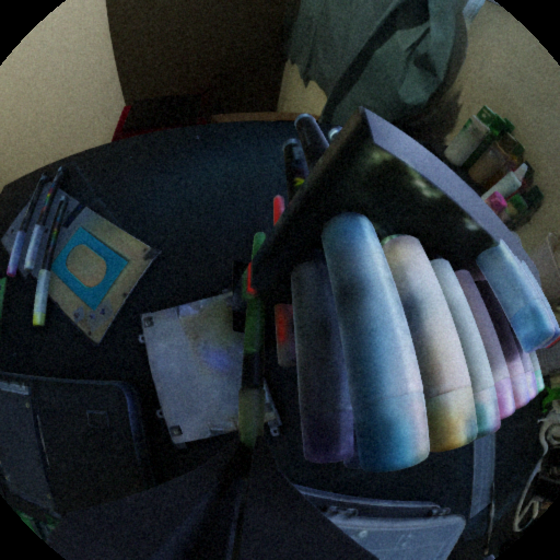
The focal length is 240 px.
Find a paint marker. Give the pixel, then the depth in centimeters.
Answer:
(521, 316), 4.2 centimeters

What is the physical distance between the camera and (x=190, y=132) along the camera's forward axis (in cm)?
24.6

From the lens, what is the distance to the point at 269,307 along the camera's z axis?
0.419 ft

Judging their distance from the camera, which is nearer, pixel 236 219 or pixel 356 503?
pixel 356 503

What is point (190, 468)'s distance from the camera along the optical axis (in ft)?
0.409

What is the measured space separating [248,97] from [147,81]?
0.612m

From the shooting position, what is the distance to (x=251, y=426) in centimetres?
8.3

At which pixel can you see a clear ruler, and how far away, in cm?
[483, 447], 14.8 cm

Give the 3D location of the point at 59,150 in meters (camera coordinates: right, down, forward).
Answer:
(-1.483, -0.872, 0.981)

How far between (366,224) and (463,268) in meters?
0.049

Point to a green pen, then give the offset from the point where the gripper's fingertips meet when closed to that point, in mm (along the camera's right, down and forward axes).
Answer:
[253, 429], offset (1, -11, 0)

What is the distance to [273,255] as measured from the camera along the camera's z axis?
7.9cm

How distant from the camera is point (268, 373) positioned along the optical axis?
16.1 cm

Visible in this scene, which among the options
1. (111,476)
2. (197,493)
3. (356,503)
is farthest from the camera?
(356,503)

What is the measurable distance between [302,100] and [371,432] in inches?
52.50

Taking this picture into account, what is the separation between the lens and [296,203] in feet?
0.219

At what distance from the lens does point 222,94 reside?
109.7 centimetres

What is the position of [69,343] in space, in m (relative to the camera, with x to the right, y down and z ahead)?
(-0.170, 0.052, 0.139)

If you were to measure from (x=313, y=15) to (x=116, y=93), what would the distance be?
1104 mm

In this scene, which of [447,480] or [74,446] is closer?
[74,446]
